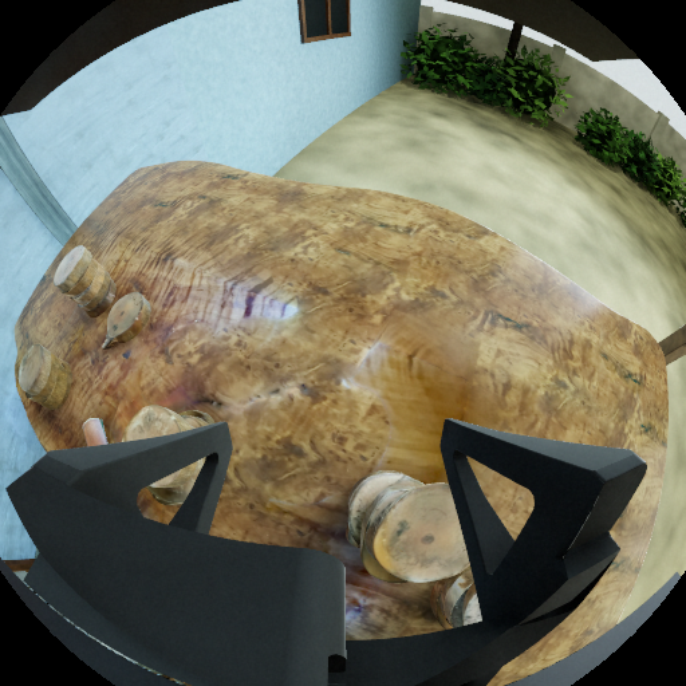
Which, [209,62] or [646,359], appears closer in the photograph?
[646,359]

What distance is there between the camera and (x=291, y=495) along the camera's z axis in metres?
0.245

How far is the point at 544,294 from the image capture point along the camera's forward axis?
34.0 cm

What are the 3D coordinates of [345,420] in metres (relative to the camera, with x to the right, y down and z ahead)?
(0.002, 0.077, 0.276)

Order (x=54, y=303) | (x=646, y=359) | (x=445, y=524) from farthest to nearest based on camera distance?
(x=54, y=303) > (x=646, y=359) > (x=445, y=524)

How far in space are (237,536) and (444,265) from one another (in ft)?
1.333

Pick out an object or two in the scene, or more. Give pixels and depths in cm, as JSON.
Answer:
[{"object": "wood slice", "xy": [36, 362], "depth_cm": 21.7}]

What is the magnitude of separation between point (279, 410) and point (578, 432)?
0.361 meters

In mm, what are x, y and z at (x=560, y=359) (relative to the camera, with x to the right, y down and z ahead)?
(286, 22, 296)

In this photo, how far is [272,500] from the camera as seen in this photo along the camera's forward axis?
242 mm

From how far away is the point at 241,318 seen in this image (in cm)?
32.8

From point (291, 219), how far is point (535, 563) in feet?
1.477

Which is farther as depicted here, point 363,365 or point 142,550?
point 363,365

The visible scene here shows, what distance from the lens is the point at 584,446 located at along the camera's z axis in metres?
0.045

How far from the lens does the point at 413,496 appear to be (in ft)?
0.512

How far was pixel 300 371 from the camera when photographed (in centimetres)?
29.8

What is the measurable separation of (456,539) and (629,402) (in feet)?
1.239

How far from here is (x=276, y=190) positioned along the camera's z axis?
436 millimetres
